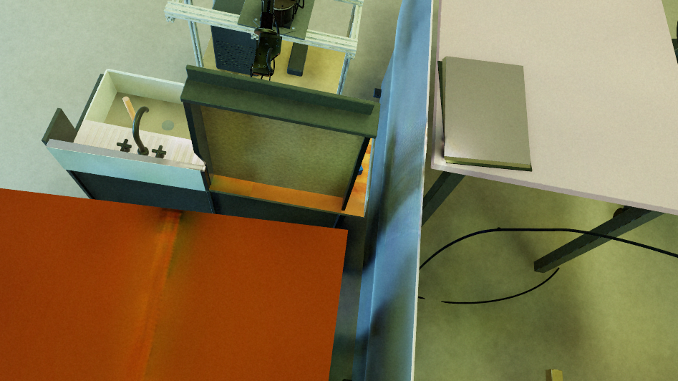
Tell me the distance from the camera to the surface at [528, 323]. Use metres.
1.66 metres.
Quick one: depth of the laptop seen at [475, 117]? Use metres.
1.12 metres.
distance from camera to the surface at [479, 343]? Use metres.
1.61 metres.
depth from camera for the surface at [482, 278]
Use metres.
1.71 metres.
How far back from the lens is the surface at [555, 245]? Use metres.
1.82 metres.
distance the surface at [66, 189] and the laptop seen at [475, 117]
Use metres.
1.40 metres.
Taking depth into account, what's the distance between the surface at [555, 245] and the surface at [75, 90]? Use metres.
1.98 metres.
